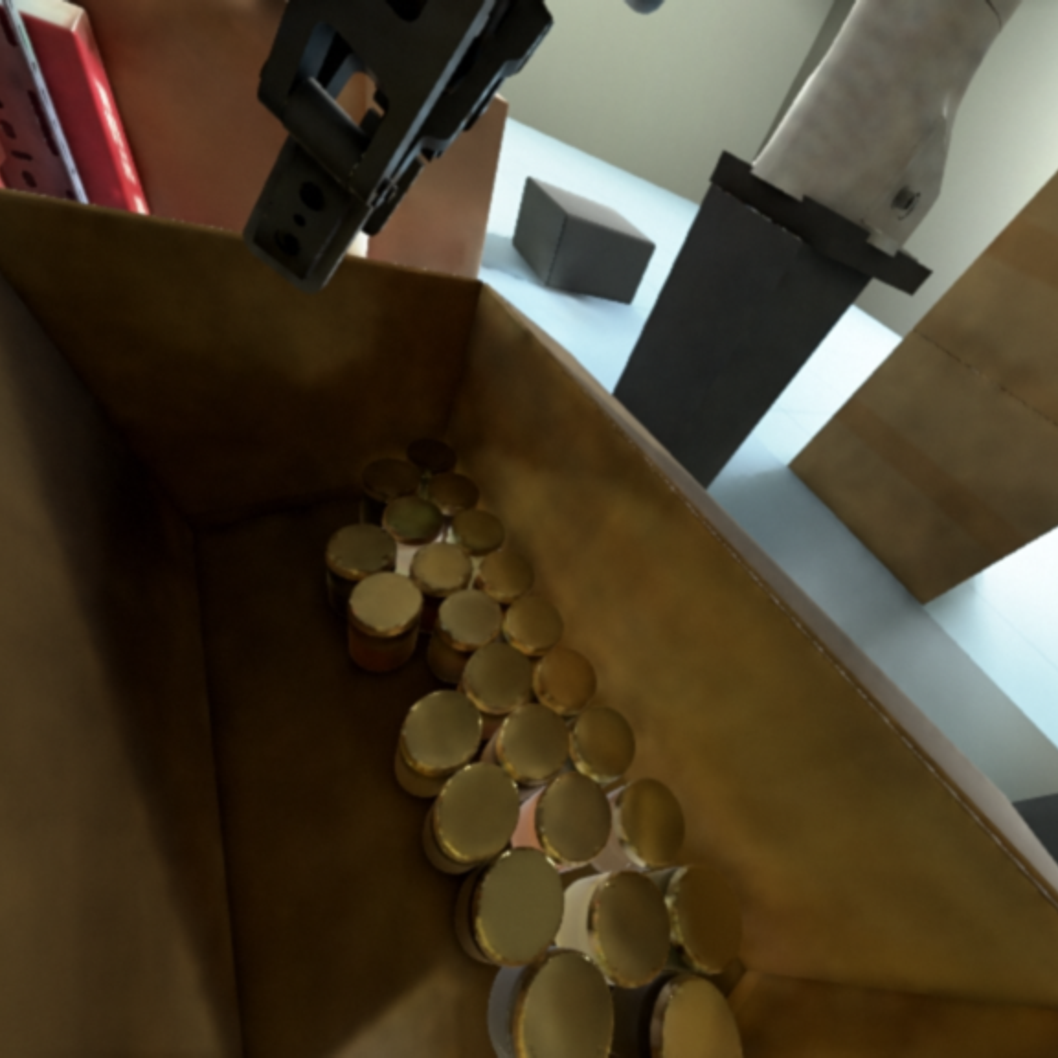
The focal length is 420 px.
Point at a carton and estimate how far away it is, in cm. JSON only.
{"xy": [970, 498], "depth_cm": 70.2}
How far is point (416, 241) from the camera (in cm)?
80.6
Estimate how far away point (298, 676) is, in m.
0.33
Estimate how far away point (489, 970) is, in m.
0.26
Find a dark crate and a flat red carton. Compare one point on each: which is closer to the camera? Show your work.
Dark crate: at (551, 225), depth ≈ 105.5 cm
Flat red carton: at (100, 177), depth ≈ 44.6 cm
Comparison: 44.6 < 105.5
Closer to the camera: flat red carton
